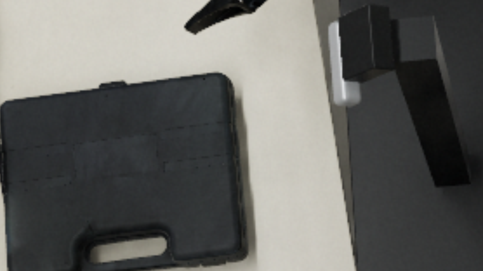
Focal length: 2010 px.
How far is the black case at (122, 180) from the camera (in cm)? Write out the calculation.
True size ≈ 27.1 cm
Endpoints: (5, 191), (241, 169)
Size in the image = √((241 - 5)² + (191 - 169)²) = 237 px
Distance = focal length · true size / size in the image = 2010 · 27.1 / 237 = 229.8 cm
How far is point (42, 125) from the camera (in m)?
2.302
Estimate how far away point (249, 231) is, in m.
2.292
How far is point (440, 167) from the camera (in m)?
2.177
